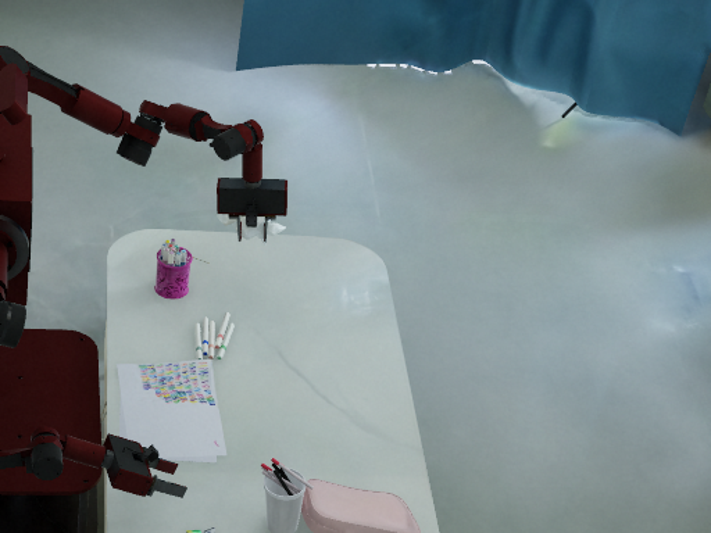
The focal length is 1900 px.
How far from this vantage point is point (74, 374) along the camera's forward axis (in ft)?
14.46

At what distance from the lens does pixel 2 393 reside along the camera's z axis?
4.32 meters

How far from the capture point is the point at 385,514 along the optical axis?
13.044 ft

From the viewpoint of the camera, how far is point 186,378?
4300mm

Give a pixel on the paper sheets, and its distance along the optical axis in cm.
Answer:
(174, 389), 427.0 cm

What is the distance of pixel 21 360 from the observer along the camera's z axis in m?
4.42

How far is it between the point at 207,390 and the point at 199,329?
0.20m

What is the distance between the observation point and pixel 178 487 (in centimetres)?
386.1

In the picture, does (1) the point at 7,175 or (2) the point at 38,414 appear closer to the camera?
(1) the point at 7,175

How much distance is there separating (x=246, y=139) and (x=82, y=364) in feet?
2.27

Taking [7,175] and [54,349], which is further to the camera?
[54,349]

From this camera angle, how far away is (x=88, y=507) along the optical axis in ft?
14.21

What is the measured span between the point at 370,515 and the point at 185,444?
457 mm

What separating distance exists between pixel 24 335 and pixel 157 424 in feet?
1.64

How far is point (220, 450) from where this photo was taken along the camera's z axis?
4.14 metres

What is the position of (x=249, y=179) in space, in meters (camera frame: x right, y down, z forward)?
(-0.240, -0.196, 4.292)

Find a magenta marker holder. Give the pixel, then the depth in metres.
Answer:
(167, 288), 4.505 metres

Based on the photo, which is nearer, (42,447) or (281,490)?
(42,447)

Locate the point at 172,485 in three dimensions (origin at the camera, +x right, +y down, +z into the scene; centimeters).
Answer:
(-37.1, 44.4, 385.4)
